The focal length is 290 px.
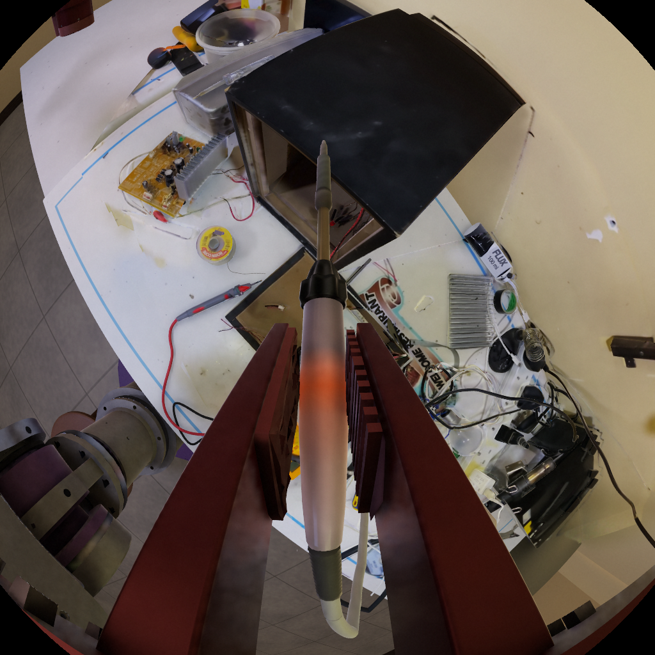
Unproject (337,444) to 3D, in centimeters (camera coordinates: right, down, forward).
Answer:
(0.2, 2.9, 6.7)

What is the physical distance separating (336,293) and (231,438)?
6.0 cm

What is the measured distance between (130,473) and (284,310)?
0.310 metres

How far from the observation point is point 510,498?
348 millimetres

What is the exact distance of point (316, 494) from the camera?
0.202 ft

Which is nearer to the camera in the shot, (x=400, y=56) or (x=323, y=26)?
(x=400, y=56)

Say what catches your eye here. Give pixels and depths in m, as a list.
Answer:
- soldering iron (327, 418): 0.069 m
- grey finned heat sink (473, 313): 0.442 m
- yellow circuit board (190, 160): 0.301 m

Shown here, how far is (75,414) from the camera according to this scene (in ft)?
1.900

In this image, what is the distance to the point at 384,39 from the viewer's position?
15.9cm

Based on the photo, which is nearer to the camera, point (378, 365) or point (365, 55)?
point (378, 365)

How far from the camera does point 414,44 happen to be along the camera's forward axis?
0.162m

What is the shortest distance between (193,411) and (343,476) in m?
0.359

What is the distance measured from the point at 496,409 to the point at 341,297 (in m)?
0.501

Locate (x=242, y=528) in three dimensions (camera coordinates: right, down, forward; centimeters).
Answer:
(-0.9, 2.2, 2.6)

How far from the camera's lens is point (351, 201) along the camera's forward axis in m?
0.394

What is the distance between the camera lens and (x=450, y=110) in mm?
173

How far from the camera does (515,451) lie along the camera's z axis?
456 mm

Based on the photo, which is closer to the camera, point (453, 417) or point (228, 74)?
point (228, 74)
